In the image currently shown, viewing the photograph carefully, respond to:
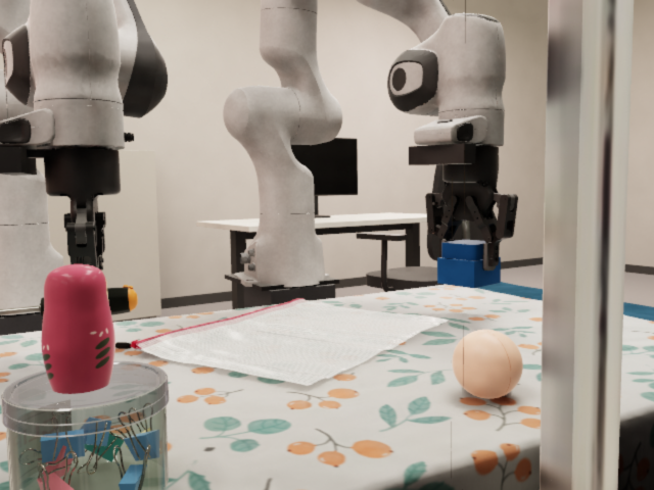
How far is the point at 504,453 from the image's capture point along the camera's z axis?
44.1cm

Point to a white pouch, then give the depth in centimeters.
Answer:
[251,338], 75.7 centimeters

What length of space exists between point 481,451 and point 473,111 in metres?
0.502

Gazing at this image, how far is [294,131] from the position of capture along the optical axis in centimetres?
118.7

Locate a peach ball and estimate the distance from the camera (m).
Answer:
(500, 375), 0.527 m

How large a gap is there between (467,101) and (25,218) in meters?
0.693

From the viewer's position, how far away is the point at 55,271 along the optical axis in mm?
356

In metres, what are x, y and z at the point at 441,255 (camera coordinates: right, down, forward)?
(0.163, 0.015, 0.883)

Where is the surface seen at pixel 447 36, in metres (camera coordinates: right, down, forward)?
(0.161, -0.280, 0.832)

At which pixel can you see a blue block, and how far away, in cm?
(462,265), 85.3 cm

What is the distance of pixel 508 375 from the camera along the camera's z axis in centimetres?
52.9

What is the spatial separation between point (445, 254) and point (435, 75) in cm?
24.8

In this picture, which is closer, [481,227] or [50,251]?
[481,227]

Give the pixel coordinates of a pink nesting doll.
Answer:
(91, 358)

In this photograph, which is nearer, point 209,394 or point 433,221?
point 209,394

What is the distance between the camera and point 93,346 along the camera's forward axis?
0.354 m

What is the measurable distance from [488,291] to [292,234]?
0.378 meters

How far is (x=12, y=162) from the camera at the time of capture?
58.7cm

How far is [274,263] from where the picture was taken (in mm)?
1191

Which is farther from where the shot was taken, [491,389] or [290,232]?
[290,232]

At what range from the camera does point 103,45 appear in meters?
0.613
